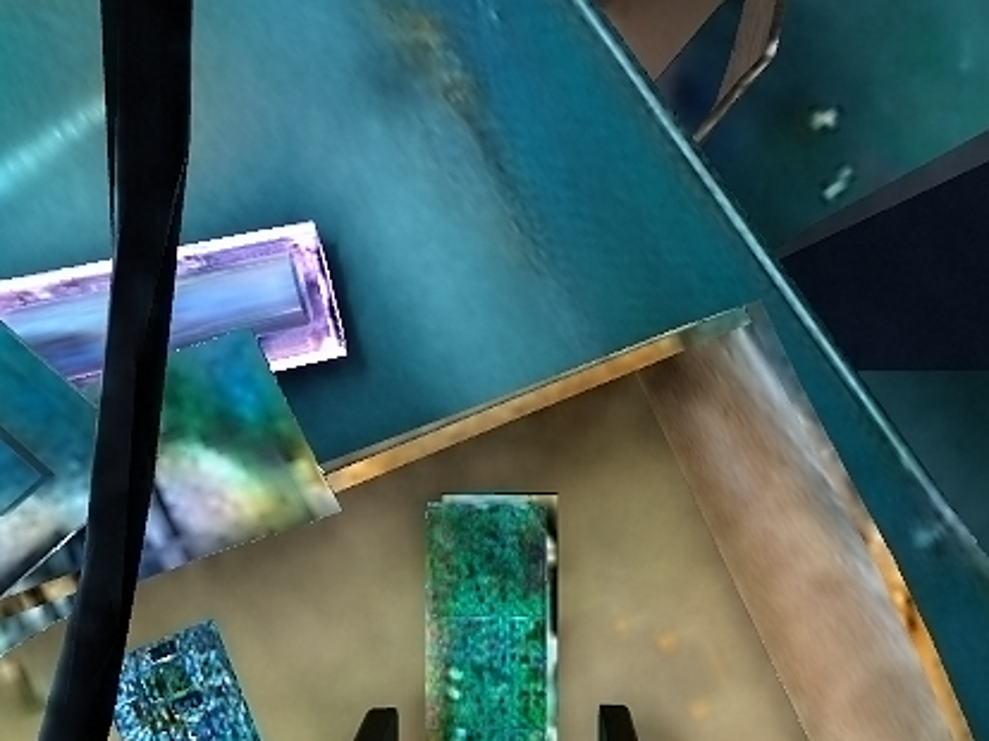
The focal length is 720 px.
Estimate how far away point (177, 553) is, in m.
0.111
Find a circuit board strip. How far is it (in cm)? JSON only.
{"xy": [493, 550], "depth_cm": 18.4}
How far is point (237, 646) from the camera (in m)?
0.188
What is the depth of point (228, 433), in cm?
11.1
